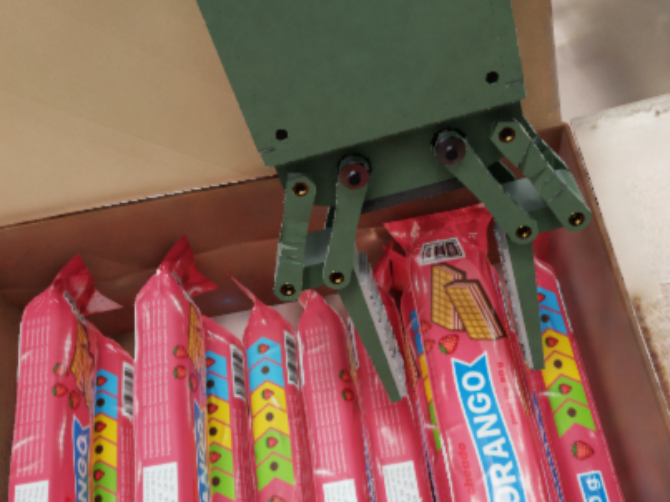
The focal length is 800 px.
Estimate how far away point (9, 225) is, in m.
0.378
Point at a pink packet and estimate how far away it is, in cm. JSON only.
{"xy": [461, 311], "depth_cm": 38.8}
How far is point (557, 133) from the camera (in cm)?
37.4
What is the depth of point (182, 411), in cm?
36.8
